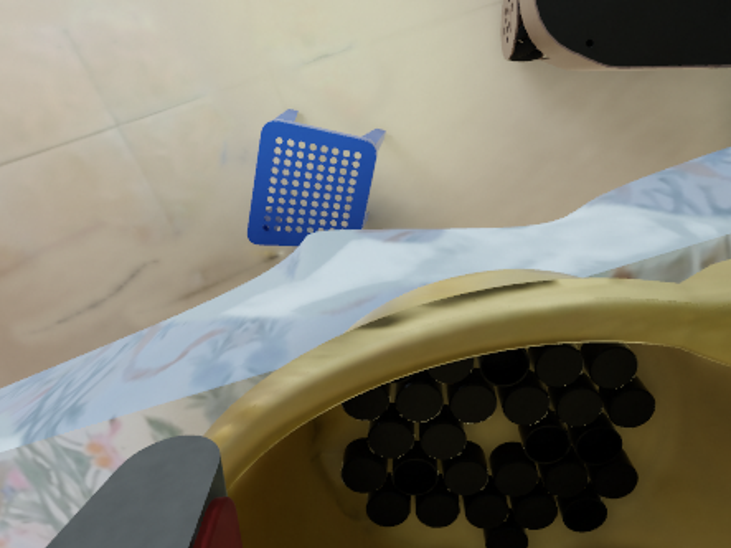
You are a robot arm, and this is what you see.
Behind the cap located at column 472, row 405, at a greater camera distance, sits the blue plastic stool located at column 261, row 230, by 20.1 inches.
In camera coordinates, point column 672, row 393 has a depth of 13.3 inches.
From the viewpoint of this photo, point column 575, row 377 is 12.8 inches away.
The distance between the lens and point column 169, row 512 is 3.4 inches.
The camera sees point column 542, row 48 at a depth of 27.7 inches.
The range from the camera to point column 502, row 311 is 6.8 inches.
The direct distance between the cap located at column 472, row 405 and the blue plastic stool located at column 261, row 230 works out to 23.6 inches.
